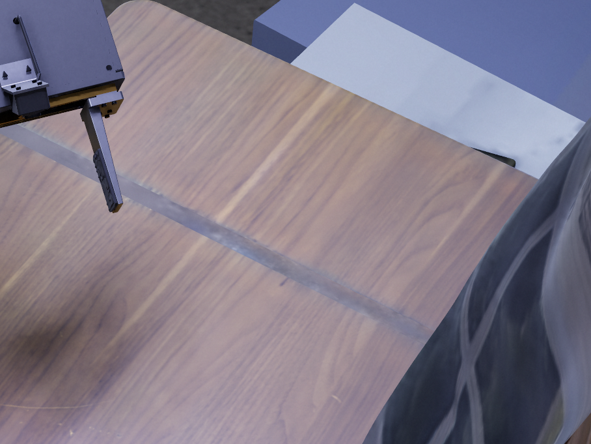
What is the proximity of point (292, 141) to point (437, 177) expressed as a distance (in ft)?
0.437

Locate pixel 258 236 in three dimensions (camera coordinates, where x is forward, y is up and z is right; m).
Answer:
(1.975, -0.012, -0.032)

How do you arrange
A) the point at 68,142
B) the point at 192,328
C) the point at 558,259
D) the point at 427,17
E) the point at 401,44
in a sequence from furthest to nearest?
the point at 427,17 → the point at 401,44 → the point at 68,142 → the point at 192,328 → the point at 558,259

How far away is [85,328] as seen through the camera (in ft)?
6.204

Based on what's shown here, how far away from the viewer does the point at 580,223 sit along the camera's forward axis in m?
0.995

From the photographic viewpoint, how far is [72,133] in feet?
6.694

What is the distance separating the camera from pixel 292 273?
1.949 meters

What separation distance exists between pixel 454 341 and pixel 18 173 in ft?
3.994

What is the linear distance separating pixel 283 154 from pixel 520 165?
846 mm

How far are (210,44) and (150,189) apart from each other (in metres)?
0.193

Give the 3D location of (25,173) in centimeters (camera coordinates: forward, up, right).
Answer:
(200.3, 4.2, -23.5)

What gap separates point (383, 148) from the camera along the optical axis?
2.058m

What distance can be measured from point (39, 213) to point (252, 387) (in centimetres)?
25.6

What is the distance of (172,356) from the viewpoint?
73.95 inches

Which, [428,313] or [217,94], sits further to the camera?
[217,94]

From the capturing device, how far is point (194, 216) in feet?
6.510

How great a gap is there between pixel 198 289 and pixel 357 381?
16.0 centimetres

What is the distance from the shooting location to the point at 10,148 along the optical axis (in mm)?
2021

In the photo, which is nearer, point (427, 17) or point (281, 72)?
point (281, 72)

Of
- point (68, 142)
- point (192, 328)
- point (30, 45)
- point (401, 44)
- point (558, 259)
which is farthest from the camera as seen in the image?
point (401, 44)

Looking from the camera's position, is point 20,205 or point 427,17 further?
point 427,17

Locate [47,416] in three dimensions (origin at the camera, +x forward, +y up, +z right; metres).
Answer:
(1.828, -0.154, -0.197)

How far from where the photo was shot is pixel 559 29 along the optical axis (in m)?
3.195
